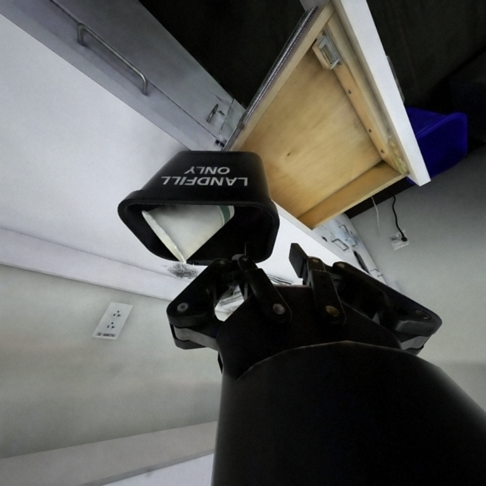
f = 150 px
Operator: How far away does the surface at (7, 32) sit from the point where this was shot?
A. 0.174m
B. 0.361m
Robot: A. 0.174m
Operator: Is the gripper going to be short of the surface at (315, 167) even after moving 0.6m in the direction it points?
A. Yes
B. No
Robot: B. No
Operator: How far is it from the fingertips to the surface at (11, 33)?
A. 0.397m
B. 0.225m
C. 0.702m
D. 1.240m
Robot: A. 0.397m
